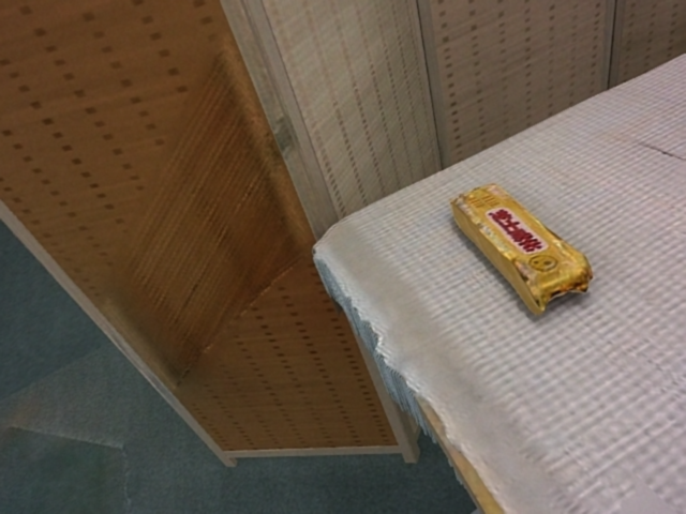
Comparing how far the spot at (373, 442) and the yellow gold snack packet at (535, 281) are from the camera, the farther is the spot at (373, 442).
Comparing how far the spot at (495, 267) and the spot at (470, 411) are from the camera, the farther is the spot at (495, 267).
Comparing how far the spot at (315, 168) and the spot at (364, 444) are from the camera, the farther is the spot at (364, 444).
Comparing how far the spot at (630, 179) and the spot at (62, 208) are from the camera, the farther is the spot at (62, 208).
